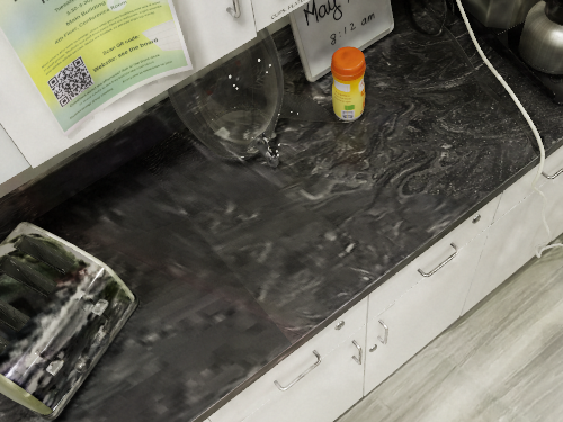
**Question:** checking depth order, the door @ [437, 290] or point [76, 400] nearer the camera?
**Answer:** point [76, 400]

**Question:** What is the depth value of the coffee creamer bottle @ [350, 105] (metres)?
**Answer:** approximately 1.45 m

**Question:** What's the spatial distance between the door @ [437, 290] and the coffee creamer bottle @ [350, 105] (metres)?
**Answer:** approximately 0.54 m

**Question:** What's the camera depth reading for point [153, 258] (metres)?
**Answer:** approximately 1.36 m

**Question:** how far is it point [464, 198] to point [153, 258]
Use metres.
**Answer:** approximately 0.66 m

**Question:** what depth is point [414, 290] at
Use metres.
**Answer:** approximately 1.53 m

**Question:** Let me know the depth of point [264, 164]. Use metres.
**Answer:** approximately 1.47 m

